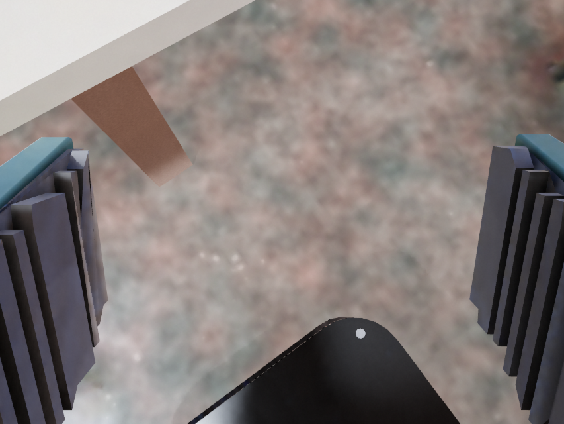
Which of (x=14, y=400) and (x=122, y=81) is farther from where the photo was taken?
(x=122, y=81)

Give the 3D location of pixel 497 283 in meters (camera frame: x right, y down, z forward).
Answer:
(0.027, 0.009, 0.072)

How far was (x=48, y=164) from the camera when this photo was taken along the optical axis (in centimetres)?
6.7

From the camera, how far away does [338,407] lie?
721mm

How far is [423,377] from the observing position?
2.386 feet

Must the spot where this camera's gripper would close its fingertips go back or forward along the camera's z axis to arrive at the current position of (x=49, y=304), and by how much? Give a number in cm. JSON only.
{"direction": "back", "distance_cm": 2.0}

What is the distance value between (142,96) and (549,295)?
75.9cm

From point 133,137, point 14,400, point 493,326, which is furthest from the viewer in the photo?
point 133,137

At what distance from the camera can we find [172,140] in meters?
0.970

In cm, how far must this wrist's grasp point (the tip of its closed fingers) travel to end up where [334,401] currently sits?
68.8

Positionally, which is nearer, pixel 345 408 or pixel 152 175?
pixel 345 408

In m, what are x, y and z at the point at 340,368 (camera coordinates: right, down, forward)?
(0.073, 0.196, 0.729)

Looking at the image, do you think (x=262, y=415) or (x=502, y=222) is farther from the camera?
(x=262, y=415)

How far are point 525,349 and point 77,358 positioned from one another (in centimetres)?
5.0

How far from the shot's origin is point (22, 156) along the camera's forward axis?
0.067 m

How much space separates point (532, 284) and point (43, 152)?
0.188ft

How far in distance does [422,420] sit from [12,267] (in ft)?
2.426

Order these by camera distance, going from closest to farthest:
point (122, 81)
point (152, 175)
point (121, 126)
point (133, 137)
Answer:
point (122, 81)
point (121, 126)
point (133, 137)
point (152, 175)

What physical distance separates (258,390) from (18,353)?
70.5cm

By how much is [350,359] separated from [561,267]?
70.0cm

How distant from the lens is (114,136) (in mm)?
821

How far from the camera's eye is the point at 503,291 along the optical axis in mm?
70

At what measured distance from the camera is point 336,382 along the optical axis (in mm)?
726

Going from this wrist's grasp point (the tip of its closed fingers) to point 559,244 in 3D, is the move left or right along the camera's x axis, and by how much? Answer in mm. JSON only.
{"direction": "right", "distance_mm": 25}

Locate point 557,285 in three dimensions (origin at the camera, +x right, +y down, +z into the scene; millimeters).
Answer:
(27, 7, 57)

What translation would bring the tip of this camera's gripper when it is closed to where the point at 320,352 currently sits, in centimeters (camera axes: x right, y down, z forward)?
(4.7, 17.4, 65.4)

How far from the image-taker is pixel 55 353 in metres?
0.060
